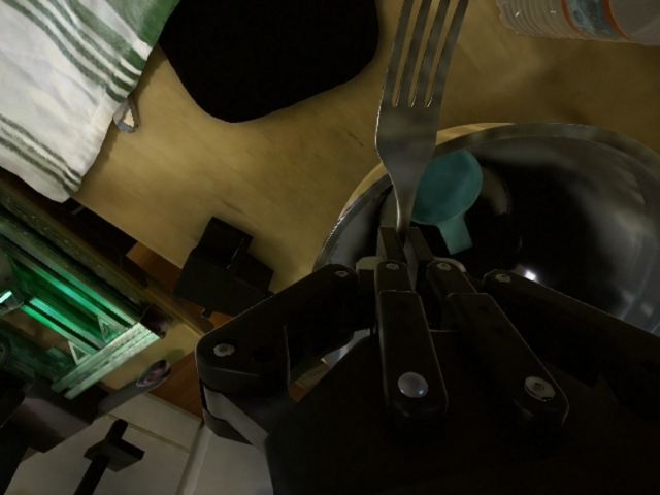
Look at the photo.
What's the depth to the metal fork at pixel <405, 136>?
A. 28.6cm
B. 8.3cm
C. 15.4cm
C
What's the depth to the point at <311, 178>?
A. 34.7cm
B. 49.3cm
A
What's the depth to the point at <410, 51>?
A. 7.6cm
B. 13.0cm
B
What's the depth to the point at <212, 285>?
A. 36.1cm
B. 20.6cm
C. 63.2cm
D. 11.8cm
A
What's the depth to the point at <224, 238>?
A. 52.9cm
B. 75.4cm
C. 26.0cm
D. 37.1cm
D
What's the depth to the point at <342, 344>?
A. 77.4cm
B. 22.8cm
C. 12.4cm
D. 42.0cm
C
